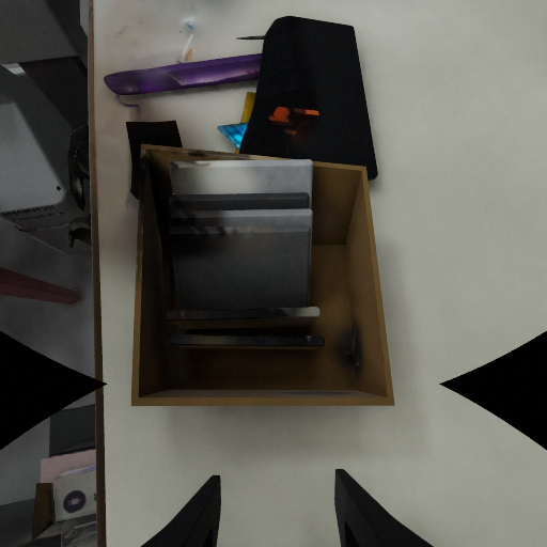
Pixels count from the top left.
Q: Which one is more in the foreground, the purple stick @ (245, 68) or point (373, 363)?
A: point (373, 363)
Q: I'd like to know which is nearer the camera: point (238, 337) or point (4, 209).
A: point (238, 337)
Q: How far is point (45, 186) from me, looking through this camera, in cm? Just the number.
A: 76.6
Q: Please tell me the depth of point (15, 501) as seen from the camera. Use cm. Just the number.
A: 88.1
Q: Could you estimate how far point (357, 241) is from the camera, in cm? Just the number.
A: 17.2
